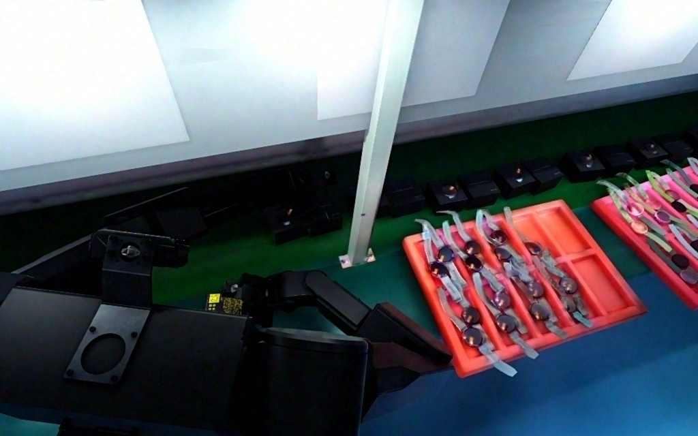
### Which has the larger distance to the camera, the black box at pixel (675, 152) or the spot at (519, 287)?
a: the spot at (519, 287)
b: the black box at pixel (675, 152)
b: the black box at pixel (675, 152)

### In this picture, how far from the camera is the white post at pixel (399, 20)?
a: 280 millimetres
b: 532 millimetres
b: 532 millimetres

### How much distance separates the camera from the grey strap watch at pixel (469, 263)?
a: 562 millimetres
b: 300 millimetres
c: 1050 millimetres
c: 1050 millimetres

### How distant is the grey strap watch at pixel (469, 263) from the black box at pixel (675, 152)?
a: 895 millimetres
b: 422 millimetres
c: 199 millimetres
a: 895 millimetres

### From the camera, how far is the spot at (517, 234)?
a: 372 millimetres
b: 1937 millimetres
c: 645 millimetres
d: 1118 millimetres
d: 1118 millimetres

